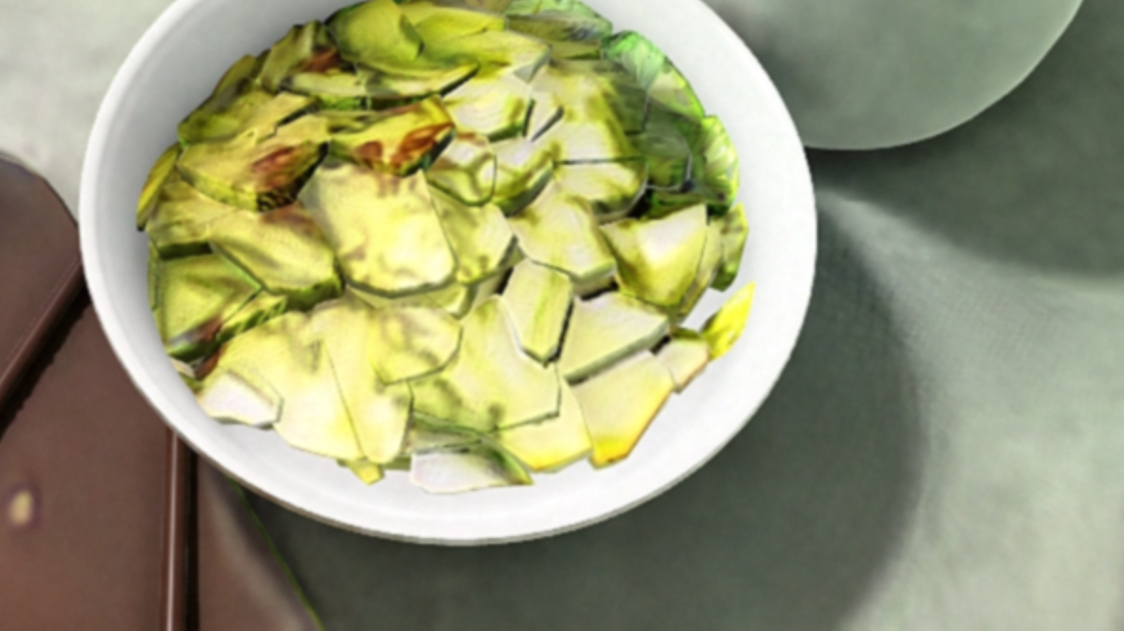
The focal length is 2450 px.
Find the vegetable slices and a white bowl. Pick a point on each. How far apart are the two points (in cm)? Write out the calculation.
Vegetable slices: pixel (207, 171), depth ≈ 59.1 cm
White bowl: pixel (721, 404), depth ≈ 56.1 cm
Offset in the image plane ≈ 13.1 cm
Depth offset = 59.1 − 56.1 = 3.0 cm
Total distance = √(offset in the image plane² + depth offset²) = √(13.1² + 3.0²) = 13.4 cm
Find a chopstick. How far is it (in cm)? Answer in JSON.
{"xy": [179, 552], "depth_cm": 58.0}
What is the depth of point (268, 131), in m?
0.591
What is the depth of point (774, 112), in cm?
60.0
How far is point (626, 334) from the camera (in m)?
0.569
